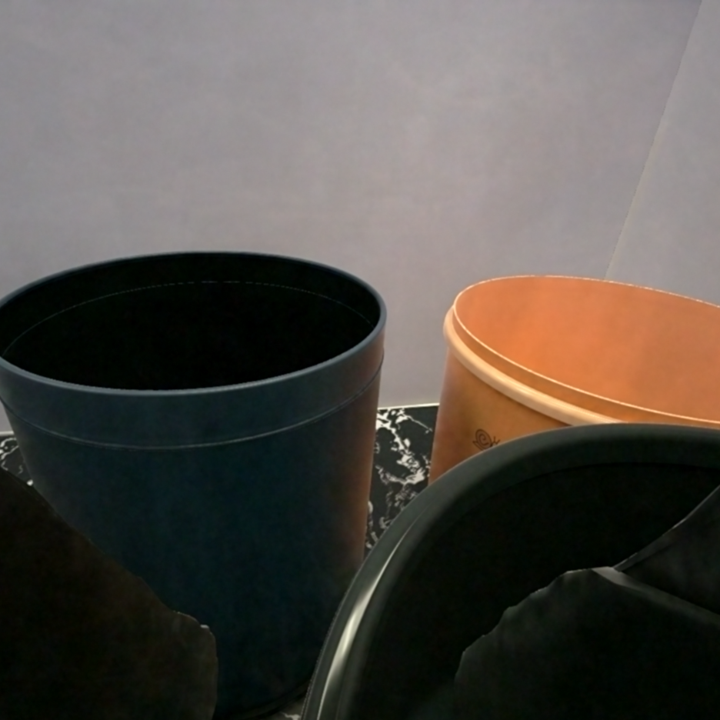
In the approach direction, what's the distance between the fingertips and the spot at pixel (281, 520)?
A. 8.5 cm B. 14.8 cm
B
In the approach direction, what's the distance between the fingertips and the spot at pixel (25, 302)?
A. 42.0 cm B. 20.3 cm
B
In the approach direction, what's the distance between the fingertips and the spot at pixel (666, 361)?
A. 17.7 cm B. 57.8 cm C. 32.0 cm
C
How much left-right adjustment before the fingers are lined up with the spot at pixel (281, 520)?
A. 2.8 cm to the right B. 2.8 cm to the left
B
